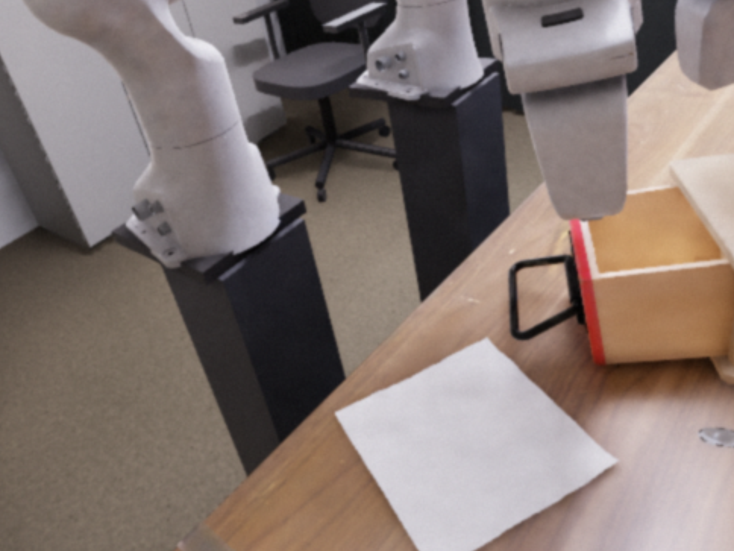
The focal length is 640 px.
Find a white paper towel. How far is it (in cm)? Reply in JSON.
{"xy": [431, 448], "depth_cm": 48.3}
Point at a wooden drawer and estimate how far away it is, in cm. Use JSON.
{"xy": [642, 261], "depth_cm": 58.6}
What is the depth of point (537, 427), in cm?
48.0
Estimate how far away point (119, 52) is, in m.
0.634
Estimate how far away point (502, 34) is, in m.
0.354
